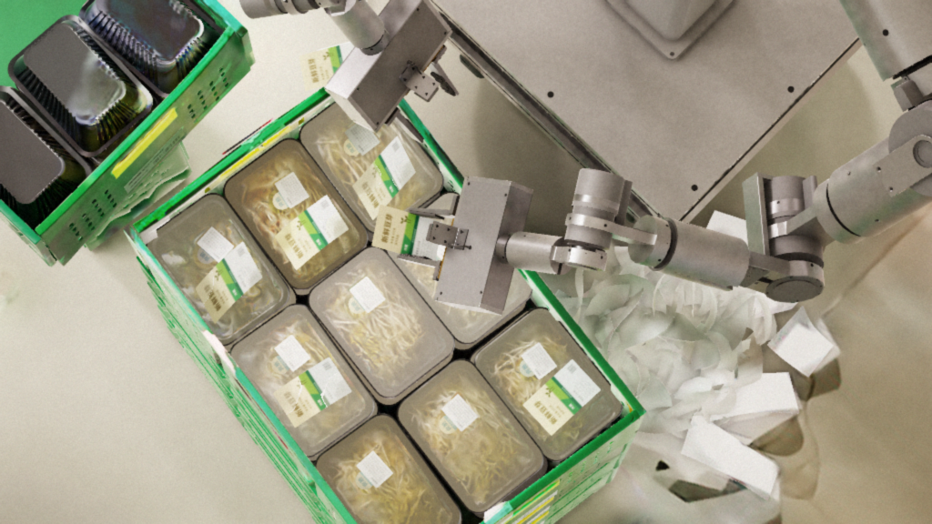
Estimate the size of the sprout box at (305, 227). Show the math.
Physical size ≈ 18.4 cm
Edge pixels: (254, 159), (336, 268)
Size in the image = √((336 − 254)² + (268 − 159)²) = 136 px
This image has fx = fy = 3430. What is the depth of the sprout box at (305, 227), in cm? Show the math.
Distance = focal length × physical size / size in the image = 3430 × 18.4 / 136 = 464.1 cm
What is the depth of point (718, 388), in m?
5.223
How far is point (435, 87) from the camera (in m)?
4.283
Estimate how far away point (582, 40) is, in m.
4.916
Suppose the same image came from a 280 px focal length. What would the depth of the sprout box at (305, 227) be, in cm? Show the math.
Distance = focal length × physical size / size in the image = 280 × 18.4 / 136 = 37.9 cm
